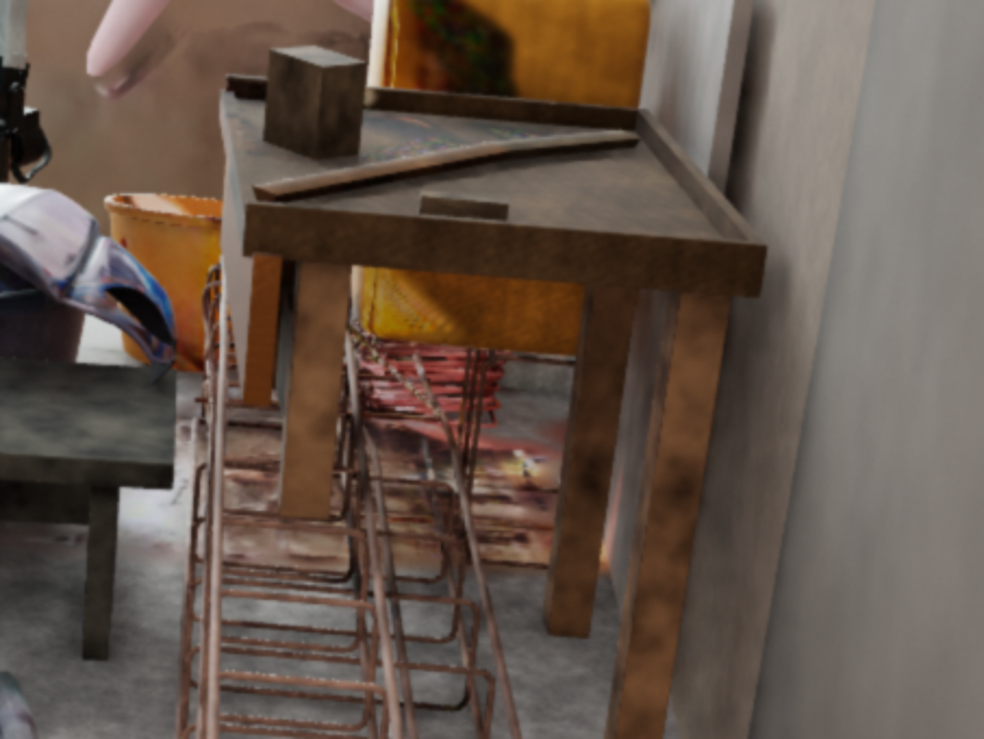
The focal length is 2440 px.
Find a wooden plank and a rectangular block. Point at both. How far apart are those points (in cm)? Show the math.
Wooden plank: pixel (392, 172), depth ≈ 201.1 cm
Rectangular block: pixel (318, 129), depth ≈ 206.9 cm
Gap across the image ≈ 7.6 cm
Depth gap = 206.9 − 201.1 = 5.8 cm
Total distance = √(gap across the image² + depth gap²) = √(7.6² + 5.8²) = 9.6 cm
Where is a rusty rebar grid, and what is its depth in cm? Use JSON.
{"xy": [216, 640], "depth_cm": 174.2}
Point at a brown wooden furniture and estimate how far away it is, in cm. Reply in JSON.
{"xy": [289, 264], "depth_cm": 220.1}
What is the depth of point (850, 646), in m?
1.553
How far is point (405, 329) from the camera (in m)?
2.401
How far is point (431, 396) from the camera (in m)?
2.583
